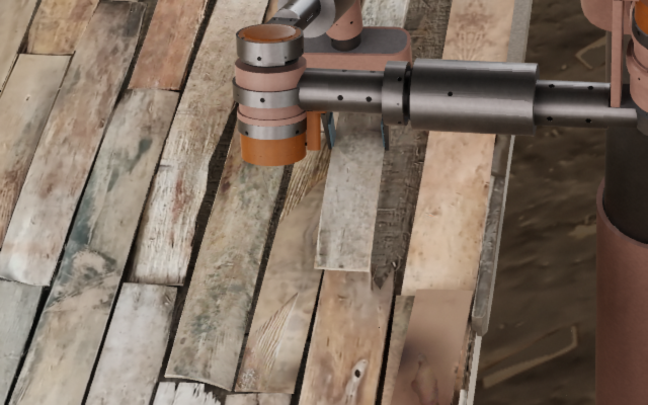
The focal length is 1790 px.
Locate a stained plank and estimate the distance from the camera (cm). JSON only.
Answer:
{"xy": [128, 176], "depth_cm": 221.5}

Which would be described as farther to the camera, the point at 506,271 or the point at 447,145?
the point at 506,271

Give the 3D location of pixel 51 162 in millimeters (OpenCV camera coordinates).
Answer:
(-342, -50, 2248)

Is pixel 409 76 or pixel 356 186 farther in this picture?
pixel 356 186

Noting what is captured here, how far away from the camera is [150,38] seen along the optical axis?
240.9cm

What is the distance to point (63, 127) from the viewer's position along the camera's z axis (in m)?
2.290

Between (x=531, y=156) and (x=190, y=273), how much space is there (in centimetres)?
148.0

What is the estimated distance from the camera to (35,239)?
2.159m

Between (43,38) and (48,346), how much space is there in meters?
0.563

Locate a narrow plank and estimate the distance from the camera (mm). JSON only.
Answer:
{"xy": [396, 350], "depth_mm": 1968}

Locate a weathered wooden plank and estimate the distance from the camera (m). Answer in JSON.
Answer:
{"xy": [98, 60], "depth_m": 2.380}

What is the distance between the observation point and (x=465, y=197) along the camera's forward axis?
2132 millimetres

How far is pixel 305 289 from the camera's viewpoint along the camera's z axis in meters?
2.064

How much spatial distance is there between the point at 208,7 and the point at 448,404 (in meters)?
0.779

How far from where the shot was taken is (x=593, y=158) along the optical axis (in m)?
3.450

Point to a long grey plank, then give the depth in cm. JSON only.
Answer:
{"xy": [349, 193], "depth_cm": 211.2}

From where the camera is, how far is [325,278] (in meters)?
2.051

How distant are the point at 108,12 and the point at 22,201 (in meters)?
0.371

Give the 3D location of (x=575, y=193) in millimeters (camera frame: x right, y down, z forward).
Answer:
(475, -16, 3388)

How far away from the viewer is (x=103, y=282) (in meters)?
2.095

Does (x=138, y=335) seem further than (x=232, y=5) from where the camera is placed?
No
